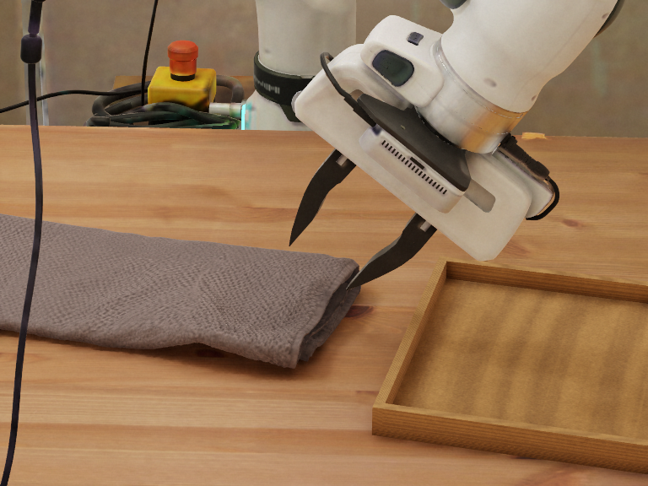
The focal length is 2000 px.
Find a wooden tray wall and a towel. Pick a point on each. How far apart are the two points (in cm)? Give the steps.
Wooden tray wall: at (535, 434), depth ~ 149.7 cm
Towel: at (107, 310), depth ~ 166.6 cm
Gap in the image plane ~ 35.0 cm
Depth gap = 166.6 - 149.7 = 16.9 cm
Straight-line distance = sqrt(gap in the image plane**2 + depth gap**2) = sqrt(35.0**2 + 16.9**2) = 38.9 cm
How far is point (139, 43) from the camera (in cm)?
271.7
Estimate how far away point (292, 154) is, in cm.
199.5
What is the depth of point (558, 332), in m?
1.662
